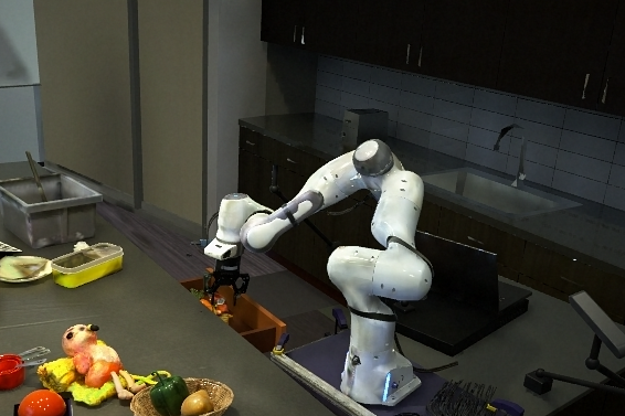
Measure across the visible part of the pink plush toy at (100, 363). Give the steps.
Physical size ≈ 8.8 cm
Endpoints: (85, 376), (115, 351)
Size in the image = √((115 - 85)² + (376 - 351)²) = 39 px
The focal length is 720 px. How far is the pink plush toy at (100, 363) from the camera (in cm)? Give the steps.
Depth = focal length · physical size / size in the image = 720 · 8.8 / 39 = 162.5 cm
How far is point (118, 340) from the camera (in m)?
1.909
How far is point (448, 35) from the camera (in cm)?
336.4
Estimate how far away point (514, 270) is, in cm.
304.8
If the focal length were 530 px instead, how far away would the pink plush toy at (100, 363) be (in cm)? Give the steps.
Depth = focal length · physical size / size in the image = 530 · 8.8 / 39 = 119.6 cm
